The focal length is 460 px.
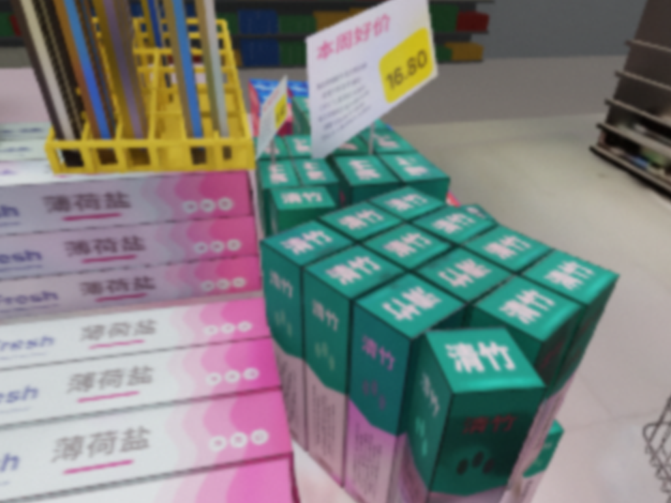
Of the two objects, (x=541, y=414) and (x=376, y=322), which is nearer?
(x=376, y=322)

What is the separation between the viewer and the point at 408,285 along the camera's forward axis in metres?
0.30

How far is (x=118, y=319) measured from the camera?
1.312 ft

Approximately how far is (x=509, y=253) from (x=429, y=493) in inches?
6.78

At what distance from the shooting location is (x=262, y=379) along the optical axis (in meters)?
0.35

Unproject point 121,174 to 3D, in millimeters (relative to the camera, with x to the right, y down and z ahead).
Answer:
(-160, -58, 359)

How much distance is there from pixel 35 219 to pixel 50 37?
130 millimetres

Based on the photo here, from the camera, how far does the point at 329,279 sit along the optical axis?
0.31 m

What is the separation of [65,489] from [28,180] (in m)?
0.21

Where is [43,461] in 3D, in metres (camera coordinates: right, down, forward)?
(-0.180, 0.132, 0.296)

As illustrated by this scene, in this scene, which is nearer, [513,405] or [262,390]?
[513,405]

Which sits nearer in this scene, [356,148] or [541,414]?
[541,414]

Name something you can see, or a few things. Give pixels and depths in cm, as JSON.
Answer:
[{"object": "white-pink carton", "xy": [176, 319], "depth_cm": 40.0}]

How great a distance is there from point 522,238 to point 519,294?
0.238 ft

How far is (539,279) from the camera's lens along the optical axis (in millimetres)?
311

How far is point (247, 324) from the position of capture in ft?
1.30

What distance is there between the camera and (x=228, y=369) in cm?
35.6

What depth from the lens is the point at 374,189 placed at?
0.43 meters
